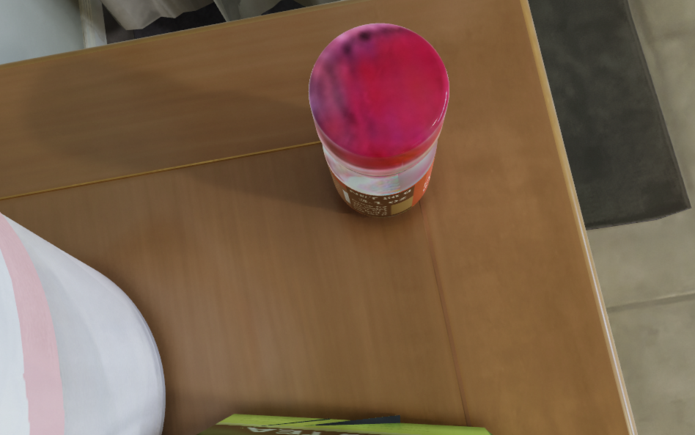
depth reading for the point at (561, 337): 0.38 m
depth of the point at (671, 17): 1.34 m
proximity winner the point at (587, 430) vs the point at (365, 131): the point at (365, 131)
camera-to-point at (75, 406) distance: 0.23 m
